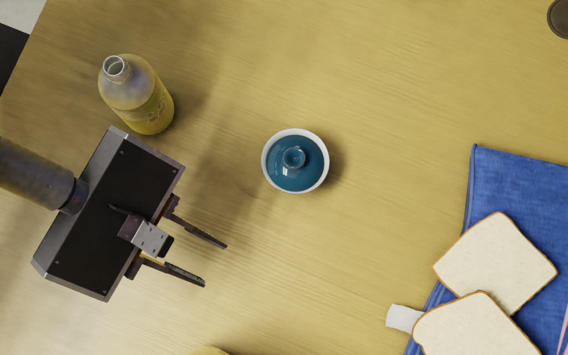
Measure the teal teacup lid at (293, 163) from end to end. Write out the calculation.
Real size: about 7.1 cm
Endpoints: (265, 163), (324, 163)
Size in pixels = 324 - 265 = 59 px
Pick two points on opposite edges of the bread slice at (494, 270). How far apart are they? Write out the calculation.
Real size: about 10.7 cm
Endpoints: (461, 235), (525, 303)
Size in pixels = sqrt((525 - 461)^2 + (303 - 235)^2) = 93 px
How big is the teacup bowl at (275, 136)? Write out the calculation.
Real size: about 8.4 cm
Endpoints: (260, 161), (330, 161)
Size in pixels = 330 - 260 = 70 px
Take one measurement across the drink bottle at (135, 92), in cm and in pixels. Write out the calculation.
Real size: about 6.5 cm
Endpoints: (115, 112), (156, 73)
Size in pixels = sqrt((156 - 115)^2 + (112 - 73)^2) = 57 px
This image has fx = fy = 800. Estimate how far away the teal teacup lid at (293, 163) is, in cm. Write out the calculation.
Depth = focal length * real size / size in pixels = 800 * 7.1 / 59 = 96.3 cm
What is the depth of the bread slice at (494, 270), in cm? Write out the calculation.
Depth = focal length * real size / size in pixels = 800 * 10.7 / 93 = 92.0 cm
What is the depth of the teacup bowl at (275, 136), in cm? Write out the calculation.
Depth = focal length * real size / size in pixels = 800 * 8.4 / 70 = 96.0 cm
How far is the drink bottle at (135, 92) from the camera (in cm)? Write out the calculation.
Depth = focal length * real size / size in pixels = 800 * 6.5 / 57 = 91.2 cm
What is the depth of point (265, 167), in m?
0.977
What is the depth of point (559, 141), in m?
1.018
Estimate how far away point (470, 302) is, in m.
0.935
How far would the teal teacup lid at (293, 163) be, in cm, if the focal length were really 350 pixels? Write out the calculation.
Depth = focal length * real size / size in pixels = 350 * 7.1 / 59 = 42.1 cm
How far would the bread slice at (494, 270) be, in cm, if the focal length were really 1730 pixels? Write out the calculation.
Depth = focal length * real size / size in pixels = 1730 * 10.7 / 93 = 199.0 cm
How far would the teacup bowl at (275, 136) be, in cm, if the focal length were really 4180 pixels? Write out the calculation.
Depth = focal length * real size / size in pixels = 4180 * 8.4 / 70 = 501.6 cm
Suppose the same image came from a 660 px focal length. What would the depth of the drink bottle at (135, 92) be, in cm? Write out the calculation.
Depth = focal length * real size / size in pixels = 660 * 6.5 / 57 = 75.3 cm
